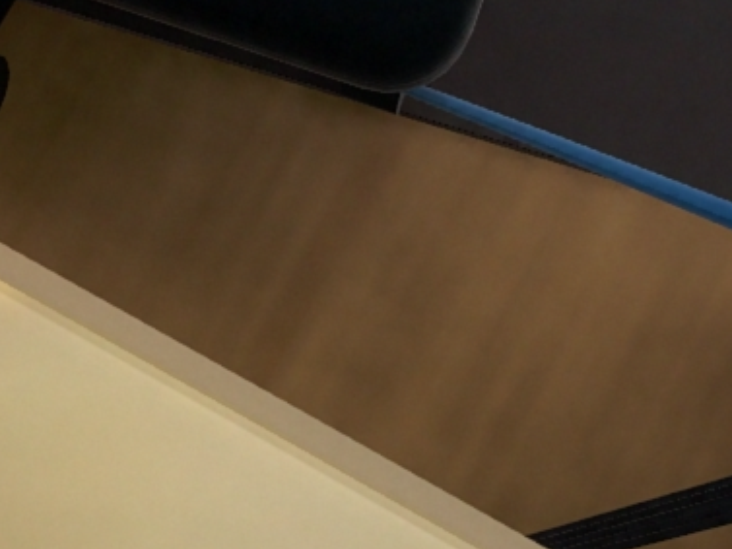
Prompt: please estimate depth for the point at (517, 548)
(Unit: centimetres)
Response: approximately 10.4 centimetres

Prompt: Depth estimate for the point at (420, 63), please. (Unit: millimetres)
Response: approximately 388 millimetres

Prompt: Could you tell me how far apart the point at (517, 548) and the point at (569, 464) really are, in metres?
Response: approximately 0.712 metres

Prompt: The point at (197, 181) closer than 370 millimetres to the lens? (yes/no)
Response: no

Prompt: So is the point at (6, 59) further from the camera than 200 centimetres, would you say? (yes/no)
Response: no

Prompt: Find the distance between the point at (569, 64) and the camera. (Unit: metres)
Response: approximately 0.804 metres

